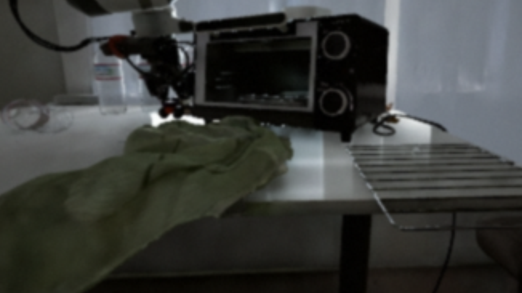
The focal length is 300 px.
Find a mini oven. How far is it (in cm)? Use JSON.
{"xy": [285, 92], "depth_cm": 53.5}
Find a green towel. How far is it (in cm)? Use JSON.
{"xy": [58, 232], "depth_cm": 25.2}
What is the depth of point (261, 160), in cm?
29.7
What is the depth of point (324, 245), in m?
1.297
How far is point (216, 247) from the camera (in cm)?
127.7
